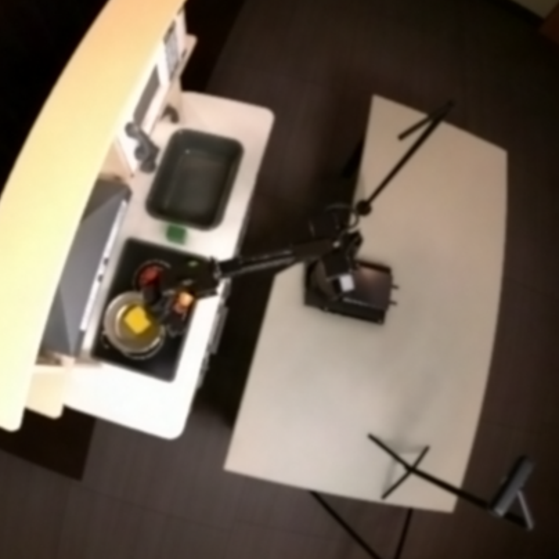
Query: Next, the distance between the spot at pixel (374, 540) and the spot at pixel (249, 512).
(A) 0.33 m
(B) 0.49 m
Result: B
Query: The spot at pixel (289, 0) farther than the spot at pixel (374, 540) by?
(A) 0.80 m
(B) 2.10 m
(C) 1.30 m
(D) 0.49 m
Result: D
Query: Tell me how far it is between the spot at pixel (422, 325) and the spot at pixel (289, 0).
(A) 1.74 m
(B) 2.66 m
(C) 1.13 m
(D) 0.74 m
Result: A
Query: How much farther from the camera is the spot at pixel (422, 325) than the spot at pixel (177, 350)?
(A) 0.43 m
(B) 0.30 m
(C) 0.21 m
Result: C
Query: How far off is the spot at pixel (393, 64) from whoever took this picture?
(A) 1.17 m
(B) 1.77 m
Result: B
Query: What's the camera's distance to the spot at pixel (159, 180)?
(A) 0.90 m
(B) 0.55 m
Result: A
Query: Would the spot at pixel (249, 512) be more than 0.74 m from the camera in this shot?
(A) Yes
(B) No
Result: A
